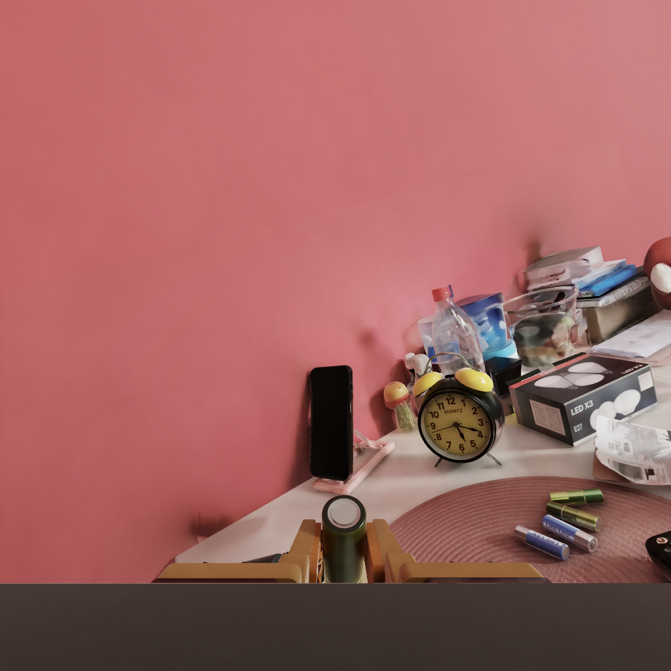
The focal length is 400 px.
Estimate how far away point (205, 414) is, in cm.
61.8
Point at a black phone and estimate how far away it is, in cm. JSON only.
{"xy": [330, 397], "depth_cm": 65.5}
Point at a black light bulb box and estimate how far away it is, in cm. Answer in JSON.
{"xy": [570, 401], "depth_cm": 53.1}
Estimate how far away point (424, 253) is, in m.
0.82
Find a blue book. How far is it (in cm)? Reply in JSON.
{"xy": [614, 280], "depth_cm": 85.9}
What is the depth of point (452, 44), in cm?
85.8
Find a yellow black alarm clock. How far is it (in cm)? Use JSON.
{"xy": [457, 403], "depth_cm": 54.5}
